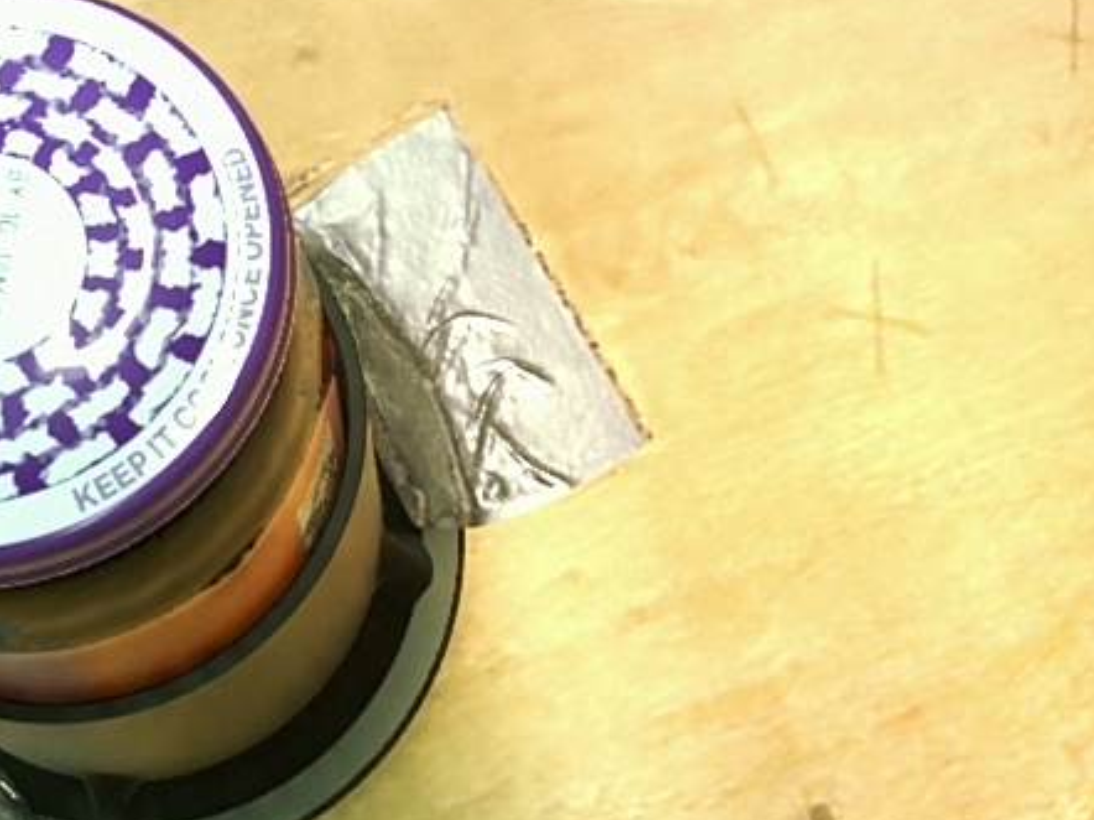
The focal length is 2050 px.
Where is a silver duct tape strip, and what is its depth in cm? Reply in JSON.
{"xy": [451, 261], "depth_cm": 35.5}
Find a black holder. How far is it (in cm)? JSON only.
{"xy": [382, 628], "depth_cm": 32.5}
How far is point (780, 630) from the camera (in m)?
0.331
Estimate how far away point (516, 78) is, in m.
0.368
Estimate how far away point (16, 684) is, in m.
0.253
